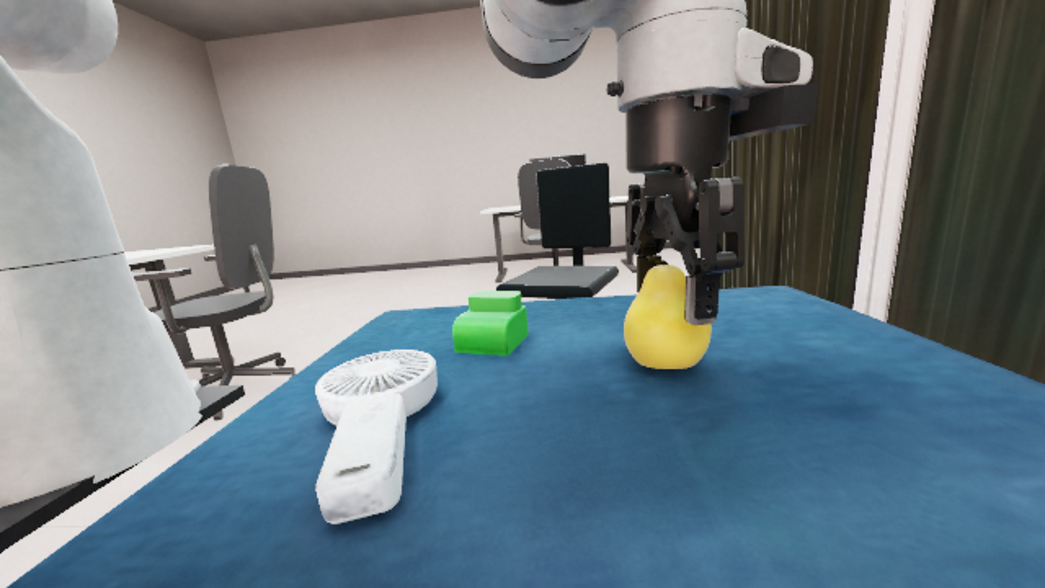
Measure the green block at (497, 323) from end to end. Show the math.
Physical size ≈ 8.1 cm
Endpoints: (453, 323), (527, 323)
Apparent size = 527 - 453 = 74 px
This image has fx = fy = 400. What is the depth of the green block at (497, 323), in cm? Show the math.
Depth = focal length × physical size / apparent size = 400 × 8.1 / 74 = 43.8 cm
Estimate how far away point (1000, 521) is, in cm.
17.7
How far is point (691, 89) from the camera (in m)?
0.26
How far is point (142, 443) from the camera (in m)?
0.28
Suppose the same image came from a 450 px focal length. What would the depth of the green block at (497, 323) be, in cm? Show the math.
Depth = focal length × physical size / apparent size = 450 × 8.1 / 74 = 49.3 cm
